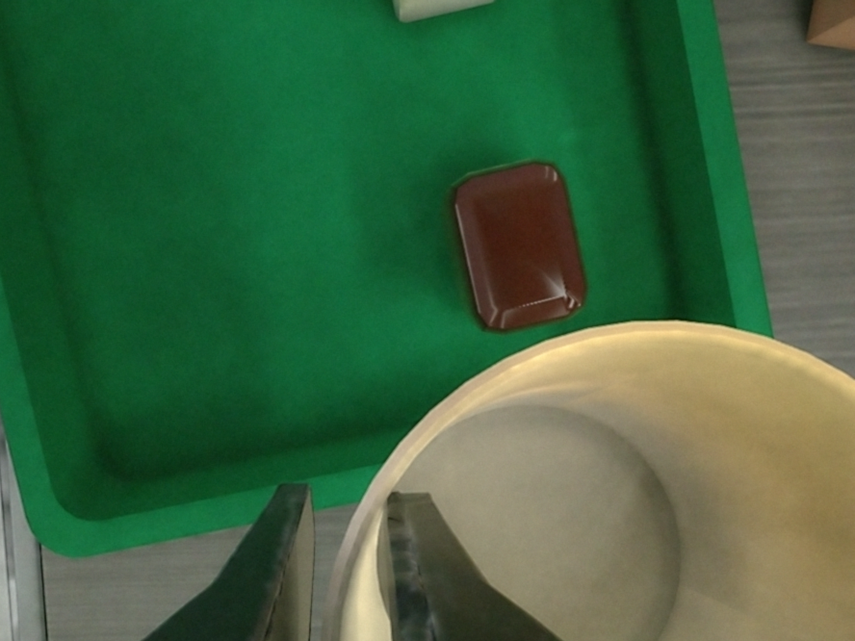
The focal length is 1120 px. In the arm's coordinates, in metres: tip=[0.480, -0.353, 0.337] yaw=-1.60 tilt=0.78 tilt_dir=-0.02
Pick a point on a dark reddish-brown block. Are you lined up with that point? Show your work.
Dark reddish-brown block: pixel (533, 267)
Going straight down, the gripper lands at: (386, 337)
Offset right in the picture: about 0.046 m
Offset up in the picture: about 0.025 m
Picture right, in the arm's axes = (cos(yaw), sin(yaw)) = (cos(-1.60), sin(-1.60)) = (-0.029, -1.000)
Picture up, in the arm's axes = (-sin(yaw), cos(yaw)) = (1.000, -0.029)
Move = offset right * picture right + offset up * picture up = 0.046 * (-0.029, -1.000) + 0.025 * (1.000, -0.029) = (0.024, -0.047) m
New position = tip + move = (0.480, -0.353) + (0.024, -0.047) = (0.504, -0.400) m
Distance to move = sqrt(0.024^2 + (-0.047)^2) = 0.053 m
Lined up (within 0.02 m)? 0.053 >= 0.02, so no
